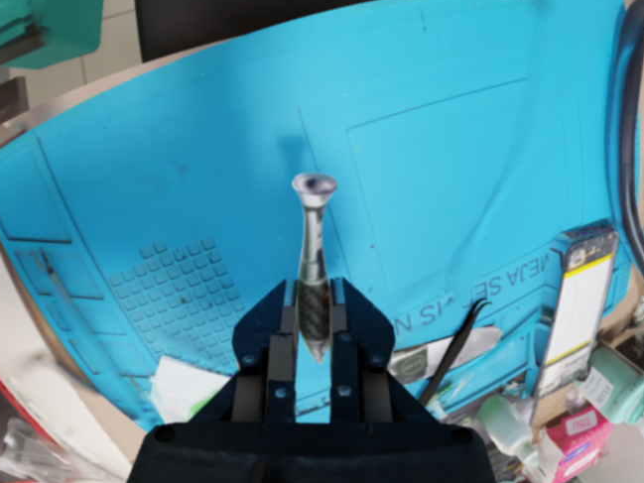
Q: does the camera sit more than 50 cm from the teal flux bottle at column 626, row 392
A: no
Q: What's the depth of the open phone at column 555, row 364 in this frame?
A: The z-distance from the camera to the open phone at column 555, row 364 is 28.3 cm.
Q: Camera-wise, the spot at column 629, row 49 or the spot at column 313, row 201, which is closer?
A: Between the spot at column 629, row 49 and the spot at column 313, row 201, the one more in the foreground is the spot at column 313, row 201.
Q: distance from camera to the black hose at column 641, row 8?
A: The range from the camera to the black hose at column 641, row 8 is 17.2 cm.
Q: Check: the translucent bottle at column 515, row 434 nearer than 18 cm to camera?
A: no
